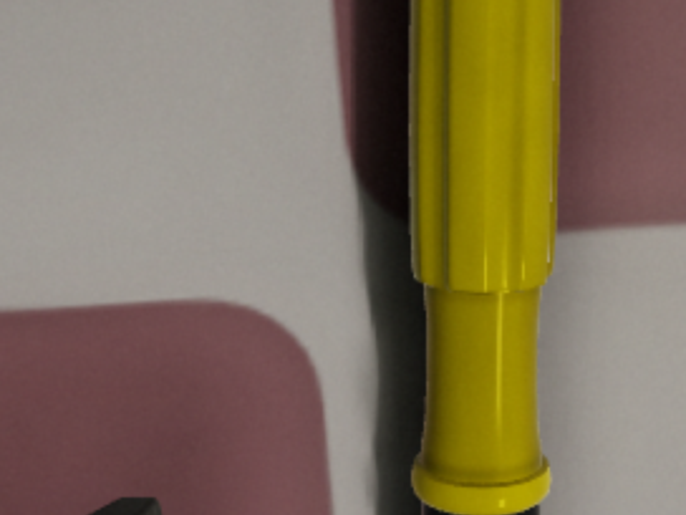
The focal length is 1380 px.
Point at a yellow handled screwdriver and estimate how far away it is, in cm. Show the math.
Location: (480, 147)
Endpoints: (411, 256), (554, 258)
Size in the image = sqrt((554 - 411)^2 + (258 - 256)^2) = 143 px
True size: about 1.7 cm
Distance from the camera = focal length * true size / size in the image = 1380 * 1.7 / 143 = 16.4 cm
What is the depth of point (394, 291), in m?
0.18
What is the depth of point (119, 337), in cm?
18.0
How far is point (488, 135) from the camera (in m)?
0.15
